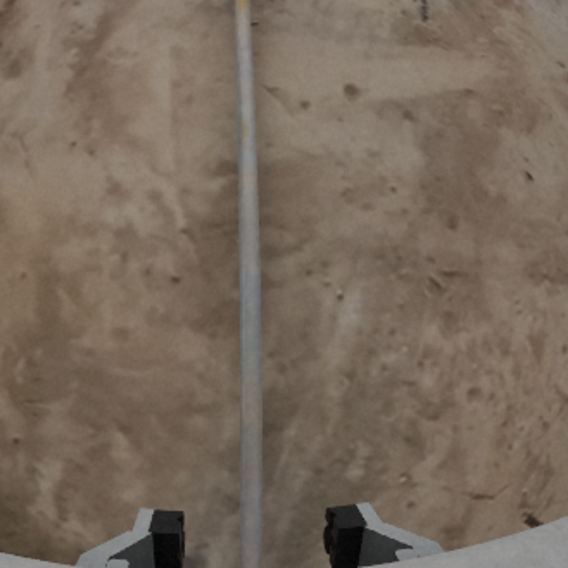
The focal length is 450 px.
- Pixel (252, 321): does the gripper go up or down in its camera picture to point straight at it? Answer in JSON.
- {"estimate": "up"}
- Quick sanity check: is the long grey rod seen at (254, 432) closer than 30 millimetres to the end effector tips? Answer in JSON.
- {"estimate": false}
- how far forward must the claw go to be level with pixel (252, 321)
In mm, please. Answer in JSON.
- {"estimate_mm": 88}
